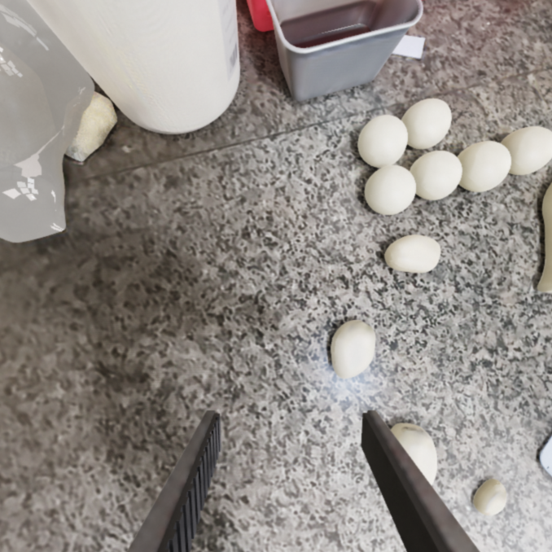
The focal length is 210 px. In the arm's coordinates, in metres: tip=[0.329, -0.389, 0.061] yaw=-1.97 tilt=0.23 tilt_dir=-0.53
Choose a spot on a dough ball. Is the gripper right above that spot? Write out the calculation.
Dough ball: at (475, 160)
Going straight down, the gripper lands at: (281, 362)
Gap right in the picture ≈ 0.210 m
Gap up in the picture ≈ 0.218 m
Picture right, in the arm's axes = (cos(yaw), sin(yaw)) = (cos(-1.97), sin(-1.97)) = (-0.389, -0.921)
Picture up, in the arm's axes = (-sin(yaw), cos(yaw)) = (0.921, -0.389)
Move = gap right × picture right + gap up × picture up = 0.210 × (-0.389, -0.921) + 0.218 × (0.921, -0.389) = (0.119, -0.278) m
Target = tip + move = (0.329, -0.389) + (0.119, -0.278) = (0.448, -0.667) m
Length of the move = √(0.119² + (-0.278)²) = 0.302 m
Lined up (within 0.02 m)? 0.302 ≥ 0.02, so no
